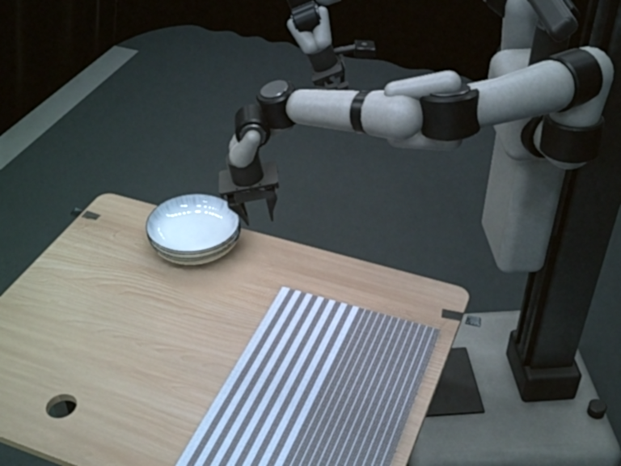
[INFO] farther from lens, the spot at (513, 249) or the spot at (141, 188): spot at (141, 188)
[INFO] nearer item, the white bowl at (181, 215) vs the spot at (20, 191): white bowl at (181, 215)
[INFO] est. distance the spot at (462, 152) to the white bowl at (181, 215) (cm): 162
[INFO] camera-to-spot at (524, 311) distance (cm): 191
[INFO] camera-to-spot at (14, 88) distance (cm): 310
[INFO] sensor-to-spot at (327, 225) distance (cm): 277
